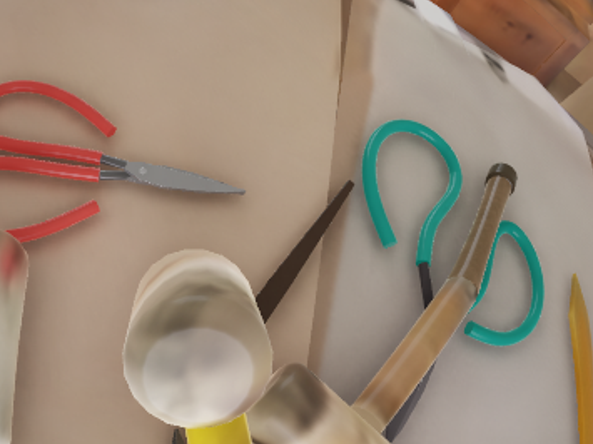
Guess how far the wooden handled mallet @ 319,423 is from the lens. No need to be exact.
17 cm.
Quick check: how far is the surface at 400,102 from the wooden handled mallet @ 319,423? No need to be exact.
Roughly 24 cm in a straight line.
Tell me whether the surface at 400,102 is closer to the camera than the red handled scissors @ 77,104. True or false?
False
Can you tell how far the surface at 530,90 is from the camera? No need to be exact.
Its depth is about 44 cm.
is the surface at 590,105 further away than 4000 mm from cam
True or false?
False
